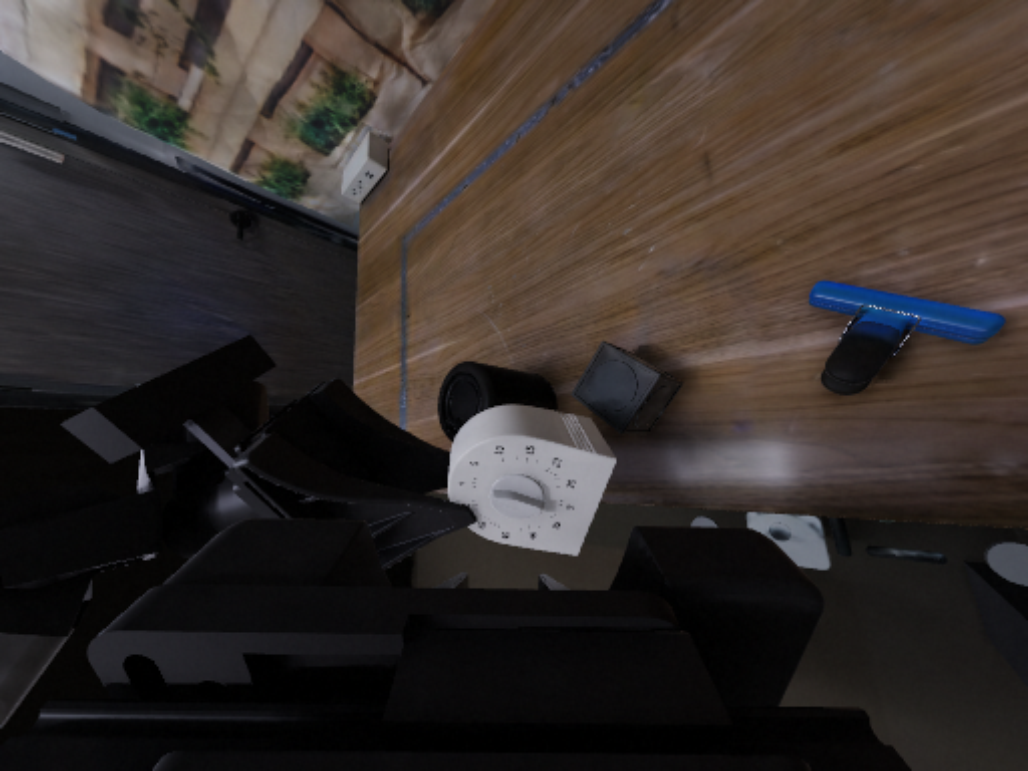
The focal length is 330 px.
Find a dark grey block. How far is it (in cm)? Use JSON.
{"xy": [621, 372], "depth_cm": 25.6}
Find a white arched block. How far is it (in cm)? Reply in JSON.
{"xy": [539, 450], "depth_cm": 18.0}
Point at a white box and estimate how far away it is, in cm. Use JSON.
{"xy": [374, 147], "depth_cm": 70.4}
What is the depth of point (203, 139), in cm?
69.0
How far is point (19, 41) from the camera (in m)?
0.525
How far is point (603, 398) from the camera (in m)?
0.264
